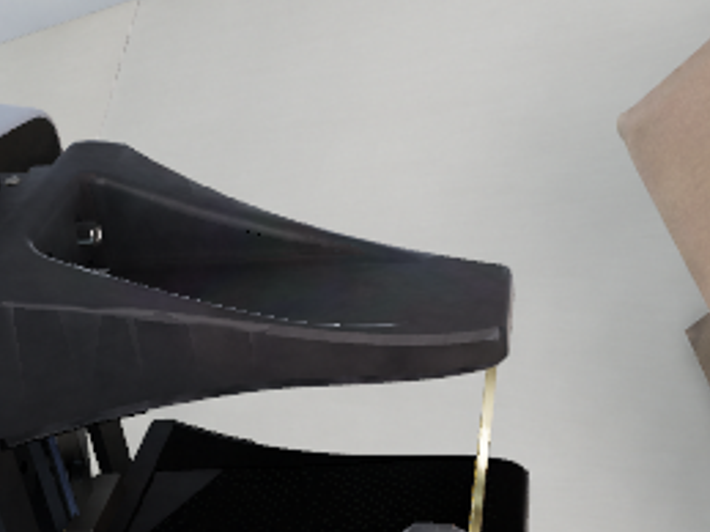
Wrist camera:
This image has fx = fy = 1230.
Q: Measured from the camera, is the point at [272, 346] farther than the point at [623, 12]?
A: Nope.
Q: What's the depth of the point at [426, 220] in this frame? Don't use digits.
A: Fifty-seven centimetres.
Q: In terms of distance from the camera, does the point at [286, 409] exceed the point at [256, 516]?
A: Yep.
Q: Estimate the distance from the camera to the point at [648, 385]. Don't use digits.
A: Forty-four centimetres.
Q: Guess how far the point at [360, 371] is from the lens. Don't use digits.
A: Eighteen centimetres.
